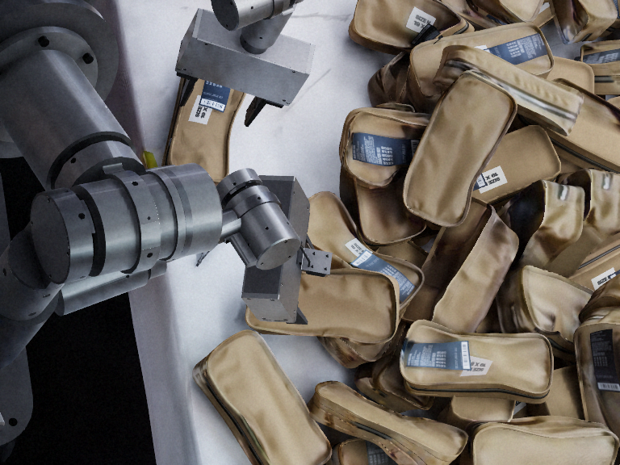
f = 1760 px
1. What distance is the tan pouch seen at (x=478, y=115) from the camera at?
2.19 meters.
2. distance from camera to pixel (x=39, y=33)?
1.48 meters.
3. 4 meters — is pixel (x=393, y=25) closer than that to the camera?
Yes.
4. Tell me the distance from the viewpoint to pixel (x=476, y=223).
2.23 meters.
